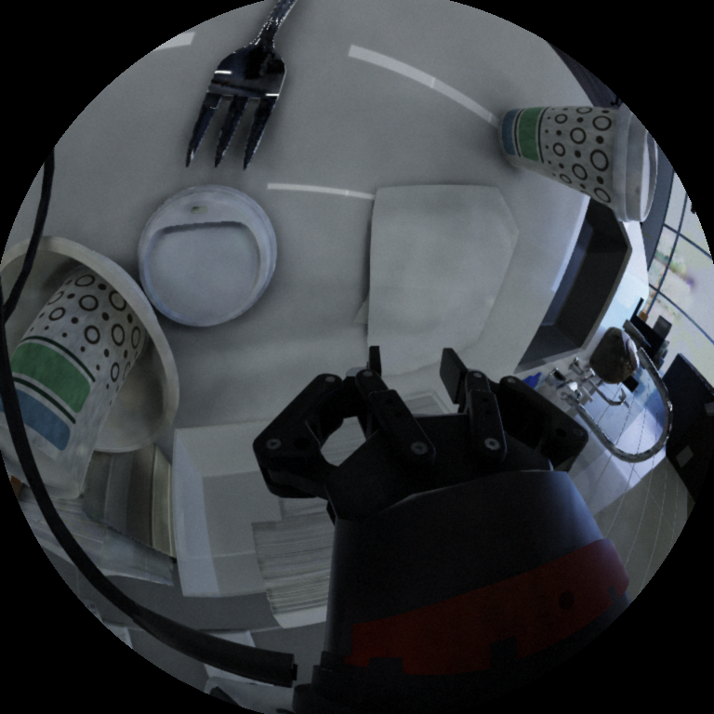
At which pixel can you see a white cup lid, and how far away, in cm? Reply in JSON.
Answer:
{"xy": [228, 268], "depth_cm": 12.6}

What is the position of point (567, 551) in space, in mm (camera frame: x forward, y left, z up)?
(22, -34, -32)

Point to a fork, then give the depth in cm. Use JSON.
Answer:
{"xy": [268, 86], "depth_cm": 7.4}

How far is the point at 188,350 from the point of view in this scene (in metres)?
0.160

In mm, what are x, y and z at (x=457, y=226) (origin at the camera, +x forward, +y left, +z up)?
(171, -79, 103)

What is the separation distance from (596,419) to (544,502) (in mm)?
894

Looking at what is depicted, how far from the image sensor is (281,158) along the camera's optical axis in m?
0.109

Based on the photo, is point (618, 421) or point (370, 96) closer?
point (370, 96)

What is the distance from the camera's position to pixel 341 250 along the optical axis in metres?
0.162

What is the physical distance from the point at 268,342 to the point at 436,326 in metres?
0.154

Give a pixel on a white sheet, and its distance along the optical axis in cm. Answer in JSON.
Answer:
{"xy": [463, 230], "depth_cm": 17.4}

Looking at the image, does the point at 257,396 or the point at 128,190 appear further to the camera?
the point at 257,396

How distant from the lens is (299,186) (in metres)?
0.124

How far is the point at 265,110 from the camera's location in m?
0.082

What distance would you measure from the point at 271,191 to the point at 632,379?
1470mm

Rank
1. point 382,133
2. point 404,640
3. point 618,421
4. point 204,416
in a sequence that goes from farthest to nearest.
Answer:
point 618,421, point 204,416, point 382,133, point 404,640

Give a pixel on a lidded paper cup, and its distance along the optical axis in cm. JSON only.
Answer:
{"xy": [551, 155], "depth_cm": 10.0}

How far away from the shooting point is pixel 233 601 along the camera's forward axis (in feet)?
0.540

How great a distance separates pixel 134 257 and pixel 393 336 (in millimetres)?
213

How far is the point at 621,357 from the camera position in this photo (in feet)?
2.011

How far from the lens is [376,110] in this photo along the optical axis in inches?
4.09
